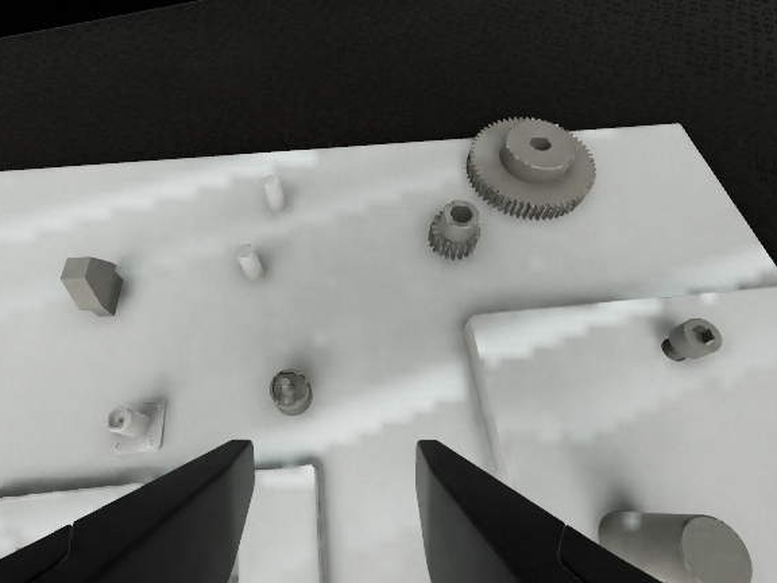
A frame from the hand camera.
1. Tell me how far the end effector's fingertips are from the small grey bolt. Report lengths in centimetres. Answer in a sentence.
That's about 14.4 centimeters.
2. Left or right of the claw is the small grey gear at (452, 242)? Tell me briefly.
Right, I think.
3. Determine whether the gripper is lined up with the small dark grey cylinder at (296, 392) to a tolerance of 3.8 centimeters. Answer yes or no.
Yes
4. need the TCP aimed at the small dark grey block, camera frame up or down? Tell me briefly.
Direction: up.
